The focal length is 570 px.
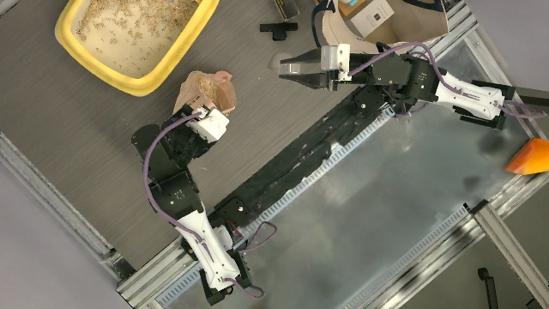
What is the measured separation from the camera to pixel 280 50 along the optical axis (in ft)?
4.97

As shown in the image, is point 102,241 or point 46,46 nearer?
point 46,46

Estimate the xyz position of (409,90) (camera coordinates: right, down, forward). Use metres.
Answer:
(0.250, -0.118, 1.056)

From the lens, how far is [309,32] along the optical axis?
4.991ft

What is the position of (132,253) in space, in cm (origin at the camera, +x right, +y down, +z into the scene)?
(-38.2, 26.7, 153.8)

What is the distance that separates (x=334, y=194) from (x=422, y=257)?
0.35m

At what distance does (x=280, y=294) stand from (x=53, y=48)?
2.937ft

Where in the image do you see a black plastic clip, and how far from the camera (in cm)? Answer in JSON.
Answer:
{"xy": [274, 29], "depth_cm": 149.2}

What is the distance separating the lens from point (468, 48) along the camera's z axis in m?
1.61

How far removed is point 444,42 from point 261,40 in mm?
517

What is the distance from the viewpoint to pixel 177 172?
1038 mm

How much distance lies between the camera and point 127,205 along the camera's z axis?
1514mm

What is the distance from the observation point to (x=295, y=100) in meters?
1.55

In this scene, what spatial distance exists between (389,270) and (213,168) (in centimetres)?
60.5

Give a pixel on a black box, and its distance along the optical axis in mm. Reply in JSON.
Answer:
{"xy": [285, 10], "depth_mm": 1454}

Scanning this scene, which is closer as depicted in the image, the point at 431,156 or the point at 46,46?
the point at 46,46

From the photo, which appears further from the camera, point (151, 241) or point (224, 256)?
point (151, 241)

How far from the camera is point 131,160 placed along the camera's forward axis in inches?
58.90

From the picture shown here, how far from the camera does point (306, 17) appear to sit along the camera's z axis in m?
1.51
